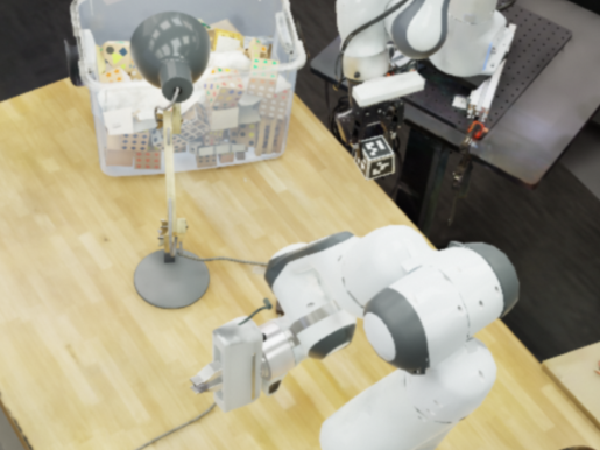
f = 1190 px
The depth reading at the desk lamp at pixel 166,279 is 2.36 metres.
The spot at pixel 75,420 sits 2.15 metres from the camera.
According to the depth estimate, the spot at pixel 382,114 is 2.32 metres from the camera.
